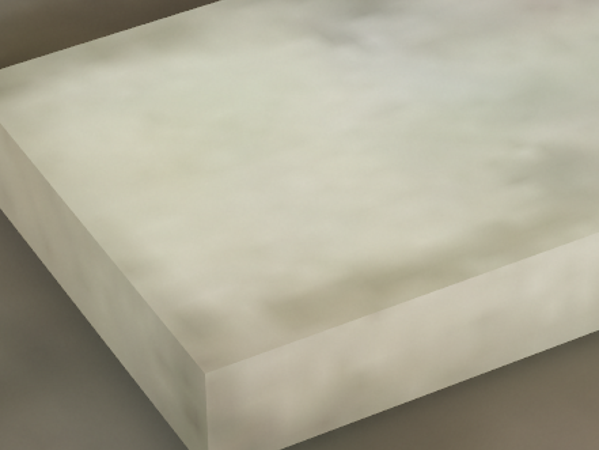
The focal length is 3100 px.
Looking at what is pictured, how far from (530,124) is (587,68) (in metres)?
0.01

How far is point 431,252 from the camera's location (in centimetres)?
32.2

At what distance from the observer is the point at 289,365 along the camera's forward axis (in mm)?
311

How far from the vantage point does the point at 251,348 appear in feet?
1.01

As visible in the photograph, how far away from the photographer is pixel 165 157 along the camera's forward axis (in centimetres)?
33.9

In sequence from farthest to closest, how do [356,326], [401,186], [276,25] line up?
1. [276,25]
2. [401,186]
3. [356,326]

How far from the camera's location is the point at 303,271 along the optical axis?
1.050ft

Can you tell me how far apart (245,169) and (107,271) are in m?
0.02

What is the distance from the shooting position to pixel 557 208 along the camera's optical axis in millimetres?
329

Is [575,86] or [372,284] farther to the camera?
[575,86]

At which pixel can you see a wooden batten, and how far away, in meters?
(193, 167), 0.337 meters

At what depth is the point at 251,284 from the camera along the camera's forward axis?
1.043 ft

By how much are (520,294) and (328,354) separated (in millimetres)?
24

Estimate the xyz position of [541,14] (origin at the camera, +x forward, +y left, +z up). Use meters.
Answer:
(0.364, -0.028, 0.025)

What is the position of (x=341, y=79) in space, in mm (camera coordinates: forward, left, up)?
(352, -5, 17)

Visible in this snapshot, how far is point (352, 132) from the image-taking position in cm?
34.3

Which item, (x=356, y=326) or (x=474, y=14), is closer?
(x=356, y=326)
